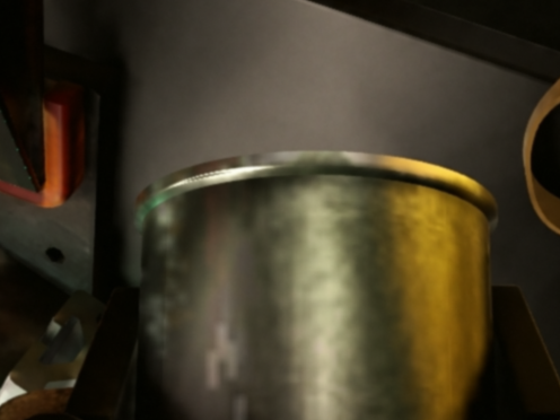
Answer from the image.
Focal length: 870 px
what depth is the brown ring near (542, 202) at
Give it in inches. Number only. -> 8.0
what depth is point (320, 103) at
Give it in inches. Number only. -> 8.6
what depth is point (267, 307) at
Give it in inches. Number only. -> 4.7
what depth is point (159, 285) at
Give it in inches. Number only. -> 5.2
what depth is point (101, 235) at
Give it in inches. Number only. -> 10.2
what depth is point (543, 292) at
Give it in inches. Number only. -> 9.0
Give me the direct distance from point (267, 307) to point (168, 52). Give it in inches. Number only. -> 4.8
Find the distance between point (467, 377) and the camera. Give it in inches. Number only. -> 4.9
